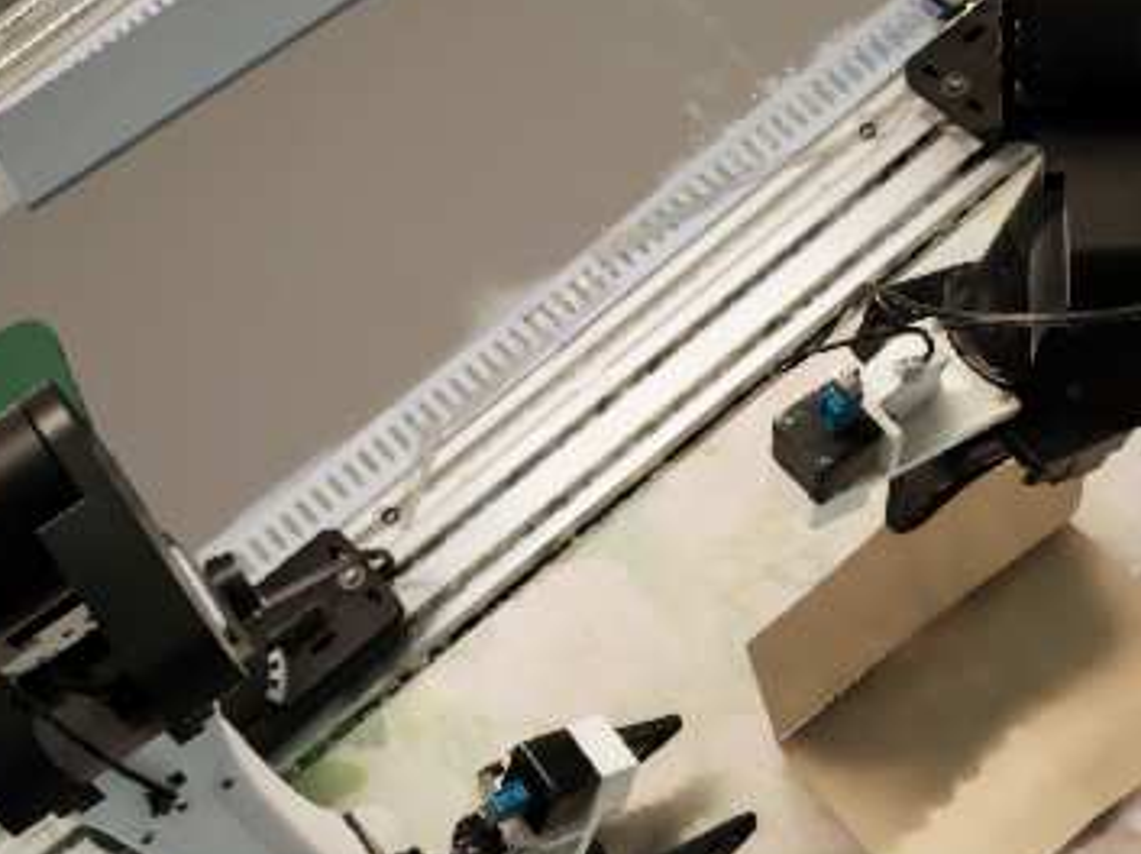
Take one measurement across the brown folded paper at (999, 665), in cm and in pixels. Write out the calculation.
Physical size ~ 18.8 cm
Endpoints: (828, 805), (1121, 566)
Size in pixels = sqrt((1121 - 828)**2 + (805 - 566)**2) = 378 px
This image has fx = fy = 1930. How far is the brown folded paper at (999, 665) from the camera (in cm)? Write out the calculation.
Depth = focal length * physical size / size in pixels = 1930 * 18.8 / 378 = 96.0 cm
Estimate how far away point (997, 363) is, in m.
0.731
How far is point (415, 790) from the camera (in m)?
0.990
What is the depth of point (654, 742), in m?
0.930
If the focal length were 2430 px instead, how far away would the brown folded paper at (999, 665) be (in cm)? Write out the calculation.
Depth = focal length * physical size / size in pixels = 2430 * 18.8 / 378 = 120.9 cm
